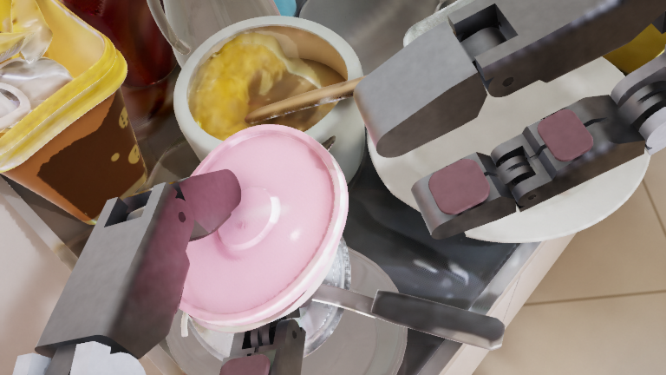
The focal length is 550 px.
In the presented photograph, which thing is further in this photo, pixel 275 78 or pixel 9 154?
pixel 275 78

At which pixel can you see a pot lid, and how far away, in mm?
(337, 299), 448 mm

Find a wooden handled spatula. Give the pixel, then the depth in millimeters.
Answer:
(345,92), 452 millimeters

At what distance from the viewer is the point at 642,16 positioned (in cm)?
21.5

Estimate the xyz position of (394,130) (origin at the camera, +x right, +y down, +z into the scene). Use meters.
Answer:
(0.026, -0.024, 0.230)

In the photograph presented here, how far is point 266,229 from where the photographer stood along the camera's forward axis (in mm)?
283

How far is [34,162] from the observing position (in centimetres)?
45.9

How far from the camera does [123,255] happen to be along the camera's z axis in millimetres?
217

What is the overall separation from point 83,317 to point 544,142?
248 mm

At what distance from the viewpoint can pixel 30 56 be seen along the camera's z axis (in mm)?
510

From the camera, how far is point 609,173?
1.554ft

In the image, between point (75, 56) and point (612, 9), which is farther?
point (75, 56)

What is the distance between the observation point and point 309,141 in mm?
295

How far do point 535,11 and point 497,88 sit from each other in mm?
32

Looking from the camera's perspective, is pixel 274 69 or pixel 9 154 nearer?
pixel 9 154

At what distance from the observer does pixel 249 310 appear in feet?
0.871

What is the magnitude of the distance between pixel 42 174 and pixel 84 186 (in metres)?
0.050

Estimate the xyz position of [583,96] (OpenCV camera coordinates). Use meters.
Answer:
(0.242, -0.088, 0.531)

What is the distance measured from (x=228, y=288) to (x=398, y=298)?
199mm
